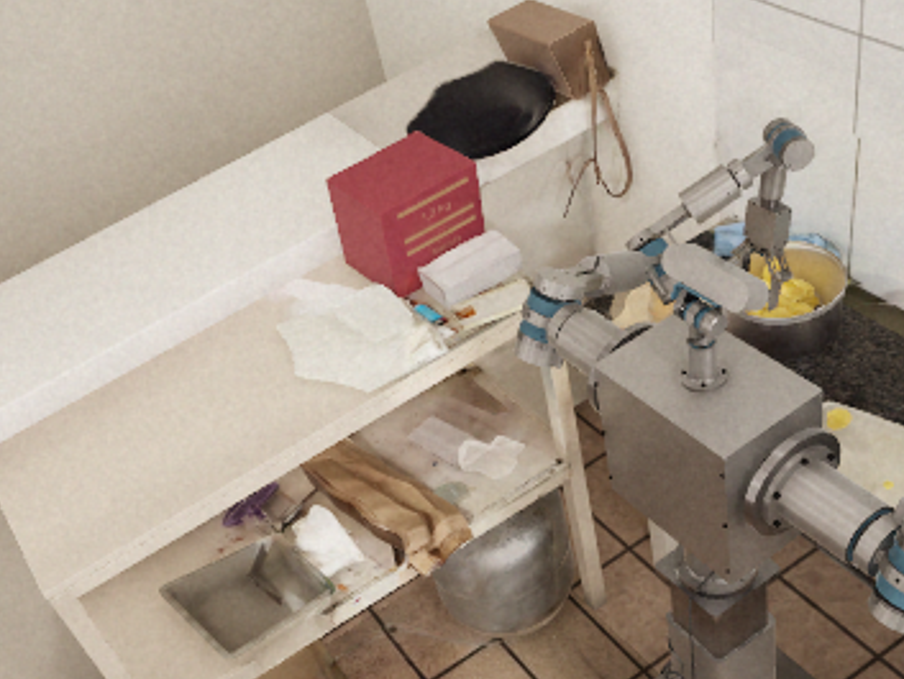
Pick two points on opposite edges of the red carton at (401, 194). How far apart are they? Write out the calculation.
Actual size ≈ 27.5 cm
Edges: (378, 151), (435, 258)
Apparent size = √((435 - 378)² + (258 - 151)²) = 121 px
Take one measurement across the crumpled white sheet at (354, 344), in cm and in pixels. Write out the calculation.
Actual size ≈ 29.3 cm
Edges: (295, 369), (422, 316)
Apparent size = √((422 - 295)² + (369 - 316)²) = 138 px
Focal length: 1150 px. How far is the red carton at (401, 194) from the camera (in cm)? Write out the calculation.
Distance = focal length · actual size / apparent size = 1150 · 27.5 / 121 = 261.4 cm
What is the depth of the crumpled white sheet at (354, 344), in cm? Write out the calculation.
Distance = focal length · actual size / apparent size = 1150 · 29.3 / 138 = 244.2 cm
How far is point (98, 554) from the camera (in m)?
2.208
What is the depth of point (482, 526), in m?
2.709
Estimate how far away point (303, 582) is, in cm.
268.1
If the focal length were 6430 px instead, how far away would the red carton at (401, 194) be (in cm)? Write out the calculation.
Distance = focal length · actual size / apparent size = 6430 · 27.5 / 121 = 1461.4 cm
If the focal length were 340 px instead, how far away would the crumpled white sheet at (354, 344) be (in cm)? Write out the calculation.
Distance = focal length · actual size / apparent size = 340 · 29.3 / 138 = 72.2 cm
